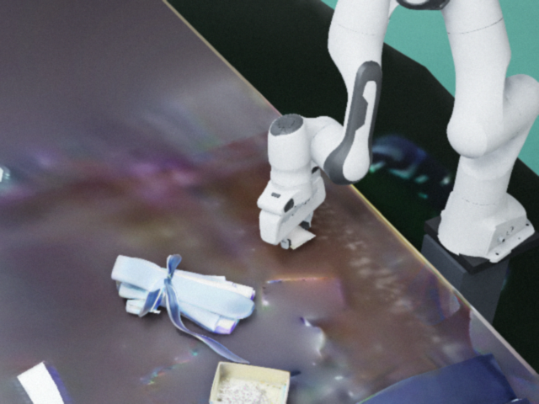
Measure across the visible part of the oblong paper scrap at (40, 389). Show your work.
Physical size ≈ 5.1 cm
Edges: (29, 396), (53, 382)
Apparent size = √((53 - 29)² + (396 - 382)²) = 28 px
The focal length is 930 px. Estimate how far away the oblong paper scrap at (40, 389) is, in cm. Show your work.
Distance from the camera = focal length · physical size / apparent size = 930 · 5.1 / 28 = 169.4 cm
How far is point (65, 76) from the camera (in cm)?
258.8
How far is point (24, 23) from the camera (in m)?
2.799
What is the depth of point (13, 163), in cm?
228.3
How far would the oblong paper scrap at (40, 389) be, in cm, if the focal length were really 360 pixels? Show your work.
Distance from the camera = focal length · physical size / apparent size = 360 · 5.1 / 28 = 65.6 cm
